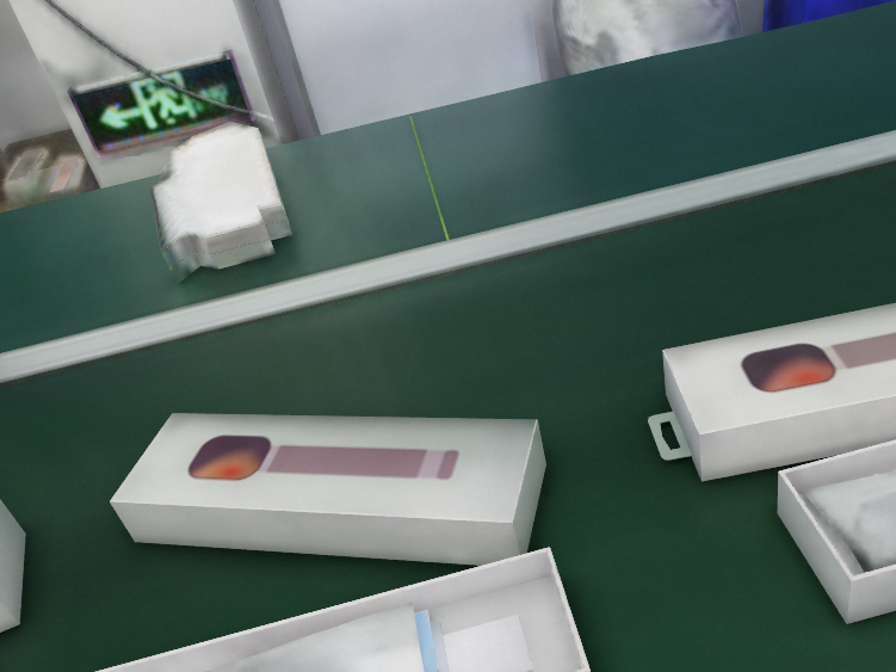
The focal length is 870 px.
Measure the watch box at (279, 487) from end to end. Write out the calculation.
True size ≈ 24.3 cm
Edges: (121, 485), (540, 492)
Size in the image = √((540 − 121)² + (492 − 485)²) = 419 px
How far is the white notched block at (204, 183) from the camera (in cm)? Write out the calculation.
True size ≈ 11.5 cm
Edges: (151, 200), (269, 164)
Size in the image = √((269 − 151)² + (200 − 164)²) = 123 px
Depth = focal length × true size ÷ size in the image = 870 × 11.5 ÷ 123 = 81.3 cm
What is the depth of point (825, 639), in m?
0.391
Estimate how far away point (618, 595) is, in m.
0.430
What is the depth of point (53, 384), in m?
0.675
